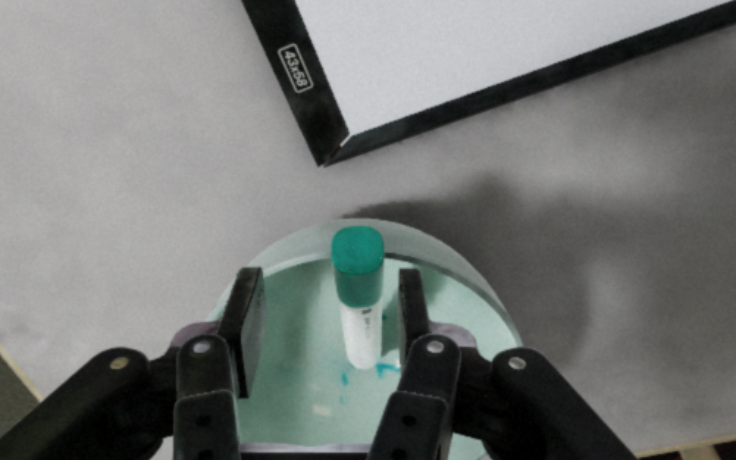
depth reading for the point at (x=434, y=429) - 0.113 meters.
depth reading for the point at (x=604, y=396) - 0.368 meters.
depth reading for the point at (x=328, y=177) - 0.291 meters.
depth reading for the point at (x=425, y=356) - 0.139 meters.
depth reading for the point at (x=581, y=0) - 0.233 meters.
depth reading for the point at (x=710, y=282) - 0.322 meters.
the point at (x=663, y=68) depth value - 0.262 meters.
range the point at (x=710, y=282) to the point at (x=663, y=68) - 0.131 meters.
